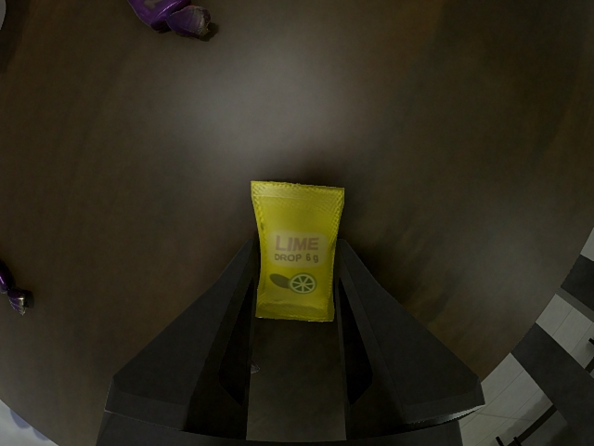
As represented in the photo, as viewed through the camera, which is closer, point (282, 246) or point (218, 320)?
point (218, 320)

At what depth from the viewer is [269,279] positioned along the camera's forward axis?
11.0 centimetres

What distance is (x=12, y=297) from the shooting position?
127 millimetres

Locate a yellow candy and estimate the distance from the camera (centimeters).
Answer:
(296,242), 10.5 centimeters

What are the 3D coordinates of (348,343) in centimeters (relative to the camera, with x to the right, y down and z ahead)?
(1.9, 4.3, 9.5)

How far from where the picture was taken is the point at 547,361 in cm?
18.3

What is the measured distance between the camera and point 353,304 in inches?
3.17

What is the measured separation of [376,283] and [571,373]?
0.921ft

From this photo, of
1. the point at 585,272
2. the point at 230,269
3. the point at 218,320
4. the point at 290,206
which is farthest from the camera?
the point at 585,272

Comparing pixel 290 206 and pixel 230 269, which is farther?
pixel 290 206

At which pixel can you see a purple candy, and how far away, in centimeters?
(17, 299), 12.8 centimeters

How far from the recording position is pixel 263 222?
10.6cm

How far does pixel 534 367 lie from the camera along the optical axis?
194 millimetres

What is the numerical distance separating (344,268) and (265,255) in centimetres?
3.2

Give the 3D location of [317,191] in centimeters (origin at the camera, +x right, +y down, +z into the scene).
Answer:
(0.8, -1.2, 10.6)

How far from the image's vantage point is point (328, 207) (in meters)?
0.107

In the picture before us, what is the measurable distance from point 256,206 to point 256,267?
2.5 centimetres

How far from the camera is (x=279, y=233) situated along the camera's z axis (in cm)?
10.5

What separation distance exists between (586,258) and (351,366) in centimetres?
31.4
